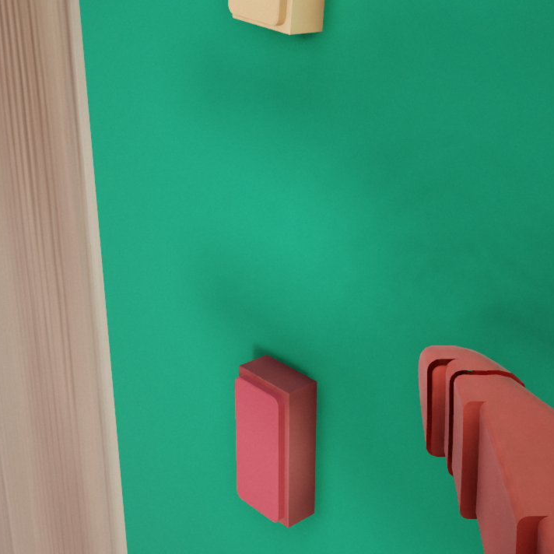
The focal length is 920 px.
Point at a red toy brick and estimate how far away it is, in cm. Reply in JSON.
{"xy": [285, 492], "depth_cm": 18.9}
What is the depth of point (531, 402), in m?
0.09
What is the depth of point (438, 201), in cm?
15.0
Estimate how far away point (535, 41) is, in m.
0.13
